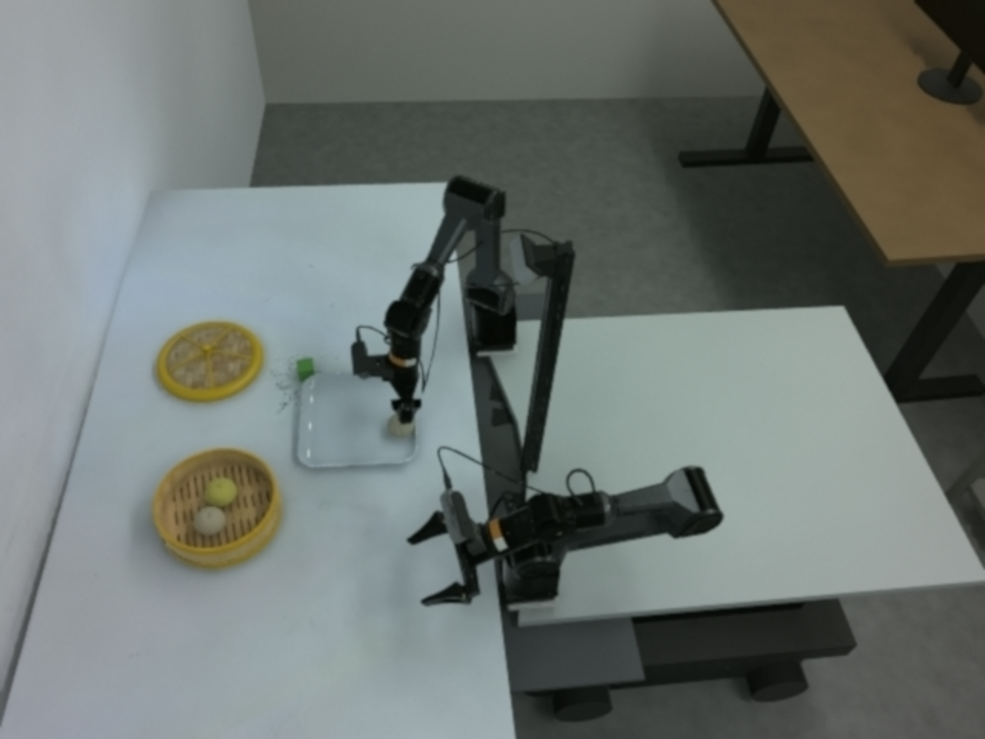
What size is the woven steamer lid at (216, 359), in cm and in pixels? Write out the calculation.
Real size ≈ 21.4 cm
Edge pixels: (156, 374), (263, 348)
Apparent size = √((263 − 156)² + (374 − 348)²) = 110 px
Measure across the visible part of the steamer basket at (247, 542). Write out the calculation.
Real size ≈ 21.4 cm
Edge pixels: (161, 536), (275, 479)
Apparent size = √((275 − 161)² + (536 − 479)²) = 127 px
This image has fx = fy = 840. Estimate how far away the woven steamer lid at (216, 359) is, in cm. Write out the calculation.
Depth = focal length × real size / apparent size = 840 × 21.4 / 110 = 163.4 cm
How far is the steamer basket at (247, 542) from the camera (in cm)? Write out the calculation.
Depth = focal length × real size / apparent size = 840 × 21.4 / 127 = 141.5 cm
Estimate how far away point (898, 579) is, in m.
1.539
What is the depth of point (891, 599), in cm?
229.5
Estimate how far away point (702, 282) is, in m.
3.076
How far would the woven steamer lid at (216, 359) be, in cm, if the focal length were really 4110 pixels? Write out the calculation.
Depth = focal length × real size / apparent size = 4110 × 21.4 / 110 = 799.6 cm
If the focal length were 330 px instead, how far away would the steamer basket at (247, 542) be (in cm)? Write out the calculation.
Depth = focal length × real size / apparent size = 330 × 21.4 / 127 = 55.6 cm
